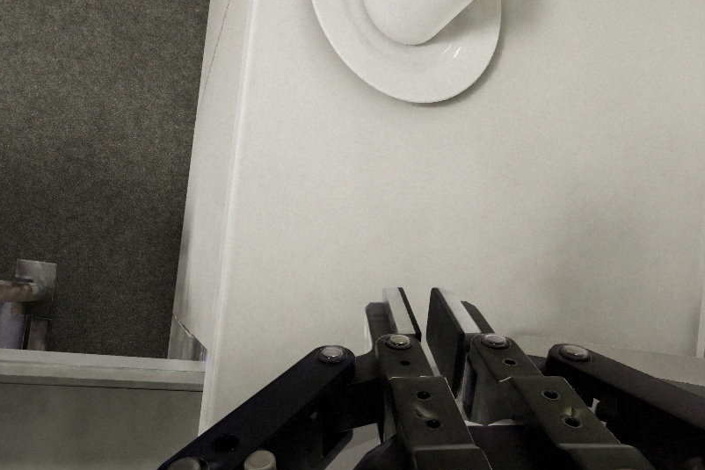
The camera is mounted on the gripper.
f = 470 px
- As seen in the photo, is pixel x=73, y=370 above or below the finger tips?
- Pixel x=73, y=370 appears below the finger tips in the photo.
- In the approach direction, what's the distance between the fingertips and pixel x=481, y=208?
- Around 297 millimetres forward.
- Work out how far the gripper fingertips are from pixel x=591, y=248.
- The gap is 427 millimetres.
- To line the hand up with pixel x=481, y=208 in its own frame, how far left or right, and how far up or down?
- Go 125 millimetres right and 29 millimetres down.
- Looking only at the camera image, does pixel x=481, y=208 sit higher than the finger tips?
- Yes.
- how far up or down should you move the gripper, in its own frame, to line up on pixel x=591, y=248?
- It's 80 millimetres down in the gripper's frame.
